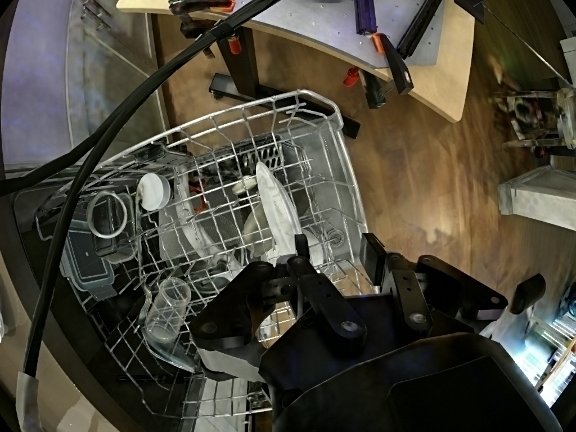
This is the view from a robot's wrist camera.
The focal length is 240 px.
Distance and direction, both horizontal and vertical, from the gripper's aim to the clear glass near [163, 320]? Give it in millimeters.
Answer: 237mm left, 192mm down
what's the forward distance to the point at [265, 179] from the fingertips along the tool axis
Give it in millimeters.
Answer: 240mm
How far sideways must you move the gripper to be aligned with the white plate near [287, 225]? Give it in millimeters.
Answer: 33mm left
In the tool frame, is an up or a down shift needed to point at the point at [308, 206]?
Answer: down
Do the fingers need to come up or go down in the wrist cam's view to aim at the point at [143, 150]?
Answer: up
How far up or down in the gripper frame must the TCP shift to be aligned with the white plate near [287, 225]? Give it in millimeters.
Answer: 52mm down
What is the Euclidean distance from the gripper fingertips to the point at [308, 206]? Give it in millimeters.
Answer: 449mm
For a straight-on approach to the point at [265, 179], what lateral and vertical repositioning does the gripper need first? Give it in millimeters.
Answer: 70mm left, 12mm up
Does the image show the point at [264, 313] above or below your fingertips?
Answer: below
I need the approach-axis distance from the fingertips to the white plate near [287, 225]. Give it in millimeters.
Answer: 190mm
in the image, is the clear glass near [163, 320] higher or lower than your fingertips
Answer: lower
